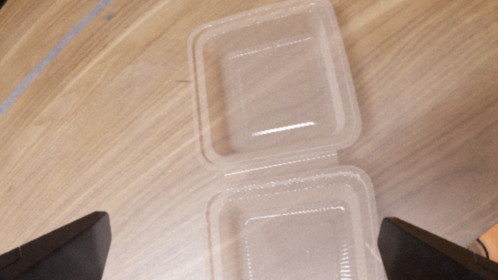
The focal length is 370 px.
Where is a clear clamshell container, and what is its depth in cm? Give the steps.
Location: (319, 215)
Opposite edges: (223, 184), (365, 173)
Span in the image = √((365 - 223)² + (184 - 173)²) = 142 px
True span ≈ 11.3 cm
Depth = focal length · true span / span in the image = 370 · 11.3 / 142 = 29.4 cm
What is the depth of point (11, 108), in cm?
49.4
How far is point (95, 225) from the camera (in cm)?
9.8
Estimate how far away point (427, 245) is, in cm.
8.3
